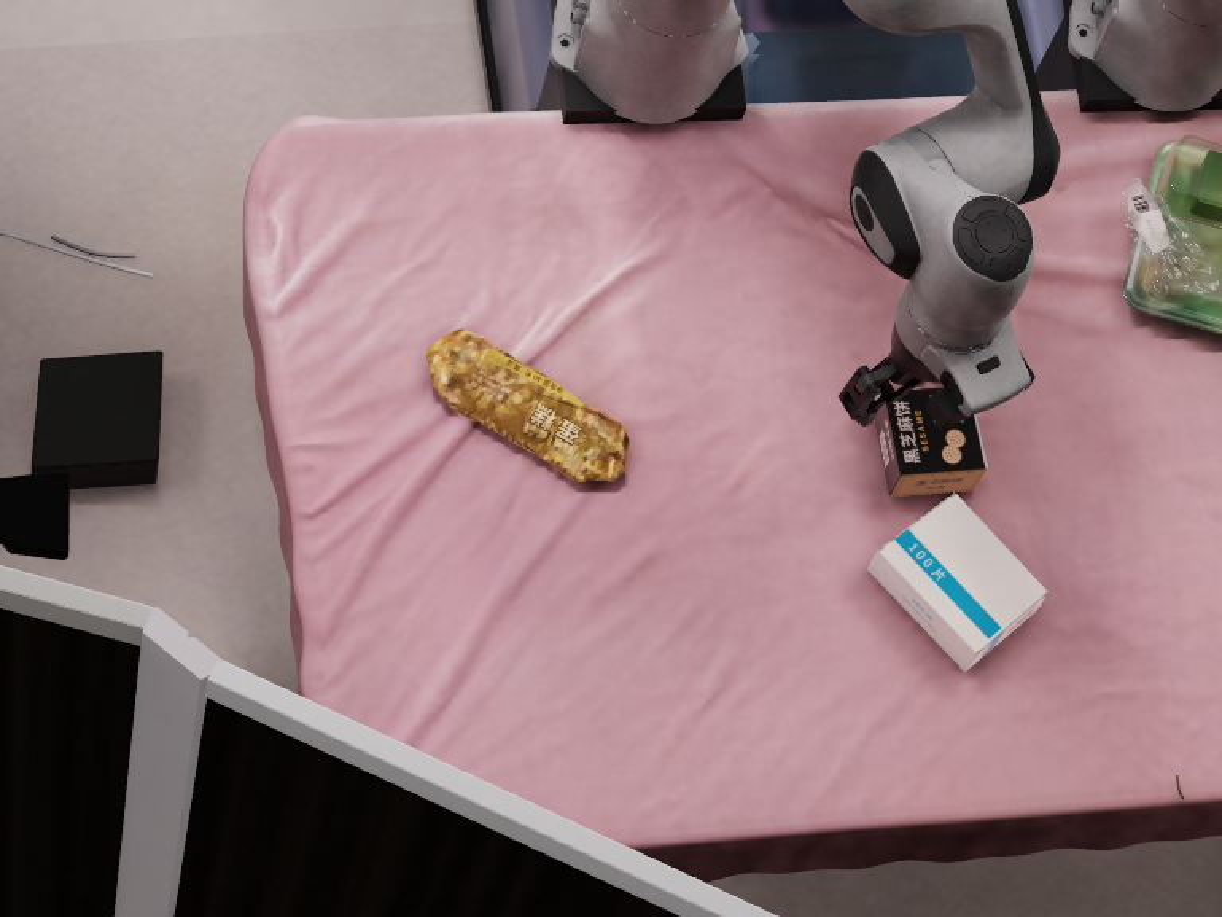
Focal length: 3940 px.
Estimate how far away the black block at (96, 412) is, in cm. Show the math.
Physical span ≈ 14.1 cm
Edges: (94, 486), (99, 355)
Apparent span = √((99 - 94)² + (486 - 355)²) = 131 px
Distance = focal length · physical span / apparent span = 3940 · 14.1 / 131 = 424.1 cm
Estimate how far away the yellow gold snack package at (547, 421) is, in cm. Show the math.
Physical span ≈ 20.9 cm
Edges: (428, 349), (625, 469)
Apparent span = √((625 - 428)² + (469 - 349)²) = 231 px
Distance = focal length · physical span / apparent span = 3940 · 20.9 / 231 = 356.5 cm
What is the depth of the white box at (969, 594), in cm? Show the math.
Physical span ≈ 13.0 cm
Edges: (908, 528), (1008, 635)
Apparent span = √((1008 - 908)² + (635 - 528)²) = 146 px
Distance = focal length · physical span / apparent span = 3940 · 13.0 / 146 = 350.8 cm
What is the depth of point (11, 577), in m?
2.357
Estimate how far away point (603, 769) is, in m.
3.443
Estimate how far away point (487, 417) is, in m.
3.533
